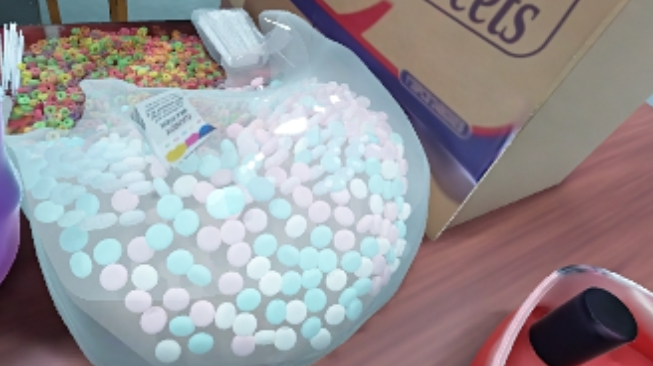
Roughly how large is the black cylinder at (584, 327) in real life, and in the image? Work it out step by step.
True span ~ 12.7 cm
Edge pixels: (535, 352), (626, 306)
Span in the image = sqrt((626 - 535)**2 + (352 - 306)**2) = 102 px
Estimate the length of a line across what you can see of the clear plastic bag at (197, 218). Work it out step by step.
True span ~ 43.2 cm
Edge pixels: (42, 270), (421, 145)
Span in the image = sqrt((421 - 42)**2 + (270 - 145)**2) = 399 px
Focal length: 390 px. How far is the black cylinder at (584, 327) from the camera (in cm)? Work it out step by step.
Depth = focal length * true span / span in the image = 390 * 12.7 / 102 = 48.6 cm
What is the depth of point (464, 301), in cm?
57.4
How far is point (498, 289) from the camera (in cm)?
60.4
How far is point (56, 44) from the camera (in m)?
0.747
